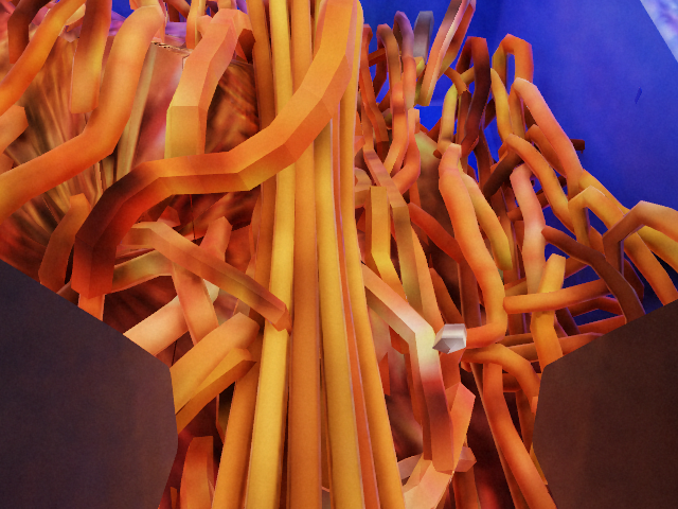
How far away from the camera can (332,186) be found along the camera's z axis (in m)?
0.13

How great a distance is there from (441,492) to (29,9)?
0.419 feet

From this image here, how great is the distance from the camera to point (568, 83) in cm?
23.5

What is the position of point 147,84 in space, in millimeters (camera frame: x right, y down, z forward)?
(-42, -37, 140)

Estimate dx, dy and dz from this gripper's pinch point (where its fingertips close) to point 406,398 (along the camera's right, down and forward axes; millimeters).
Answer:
(15, 19, 88)

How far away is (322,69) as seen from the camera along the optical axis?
110 mm

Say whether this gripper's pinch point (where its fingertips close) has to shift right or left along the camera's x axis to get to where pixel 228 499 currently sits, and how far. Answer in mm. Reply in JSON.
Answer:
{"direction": "left", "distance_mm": 18}

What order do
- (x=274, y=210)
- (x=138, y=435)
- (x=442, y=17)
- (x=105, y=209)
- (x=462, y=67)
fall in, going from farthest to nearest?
(x=442, y=17) > (x=462, y=67) > (x=274, y=210) > (x=105, y=209) > (x=138, y=435)

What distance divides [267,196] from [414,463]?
0.06 m

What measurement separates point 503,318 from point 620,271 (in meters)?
0.03

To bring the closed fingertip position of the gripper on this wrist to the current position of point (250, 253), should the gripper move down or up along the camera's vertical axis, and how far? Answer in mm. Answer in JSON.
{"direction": "up", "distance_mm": 18}

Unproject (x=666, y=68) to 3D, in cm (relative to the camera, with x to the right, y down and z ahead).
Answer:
(8.4, -4.7, 16.6)

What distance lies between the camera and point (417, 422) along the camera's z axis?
0.512 ft

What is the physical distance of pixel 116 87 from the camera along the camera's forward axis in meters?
0.12

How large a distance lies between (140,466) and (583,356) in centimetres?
4.5

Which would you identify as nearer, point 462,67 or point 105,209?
point 105,209

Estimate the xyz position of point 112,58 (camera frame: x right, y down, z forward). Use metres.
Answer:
(-0.042, -0.036, 0.119)

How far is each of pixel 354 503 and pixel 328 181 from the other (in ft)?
0.21

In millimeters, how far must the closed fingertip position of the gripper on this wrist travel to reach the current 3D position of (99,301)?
58

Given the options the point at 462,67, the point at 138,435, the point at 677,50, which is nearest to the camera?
the point at 138,435

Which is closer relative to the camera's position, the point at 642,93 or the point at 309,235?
the point at 309,235

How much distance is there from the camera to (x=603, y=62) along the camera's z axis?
0.20 meters

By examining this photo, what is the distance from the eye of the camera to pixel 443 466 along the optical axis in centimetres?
11.2

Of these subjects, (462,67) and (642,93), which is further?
(462,67)

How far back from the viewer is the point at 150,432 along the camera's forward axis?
67 millimetres

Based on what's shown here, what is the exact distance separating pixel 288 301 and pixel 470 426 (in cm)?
7.8

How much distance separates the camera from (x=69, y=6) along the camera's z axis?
0.14 m
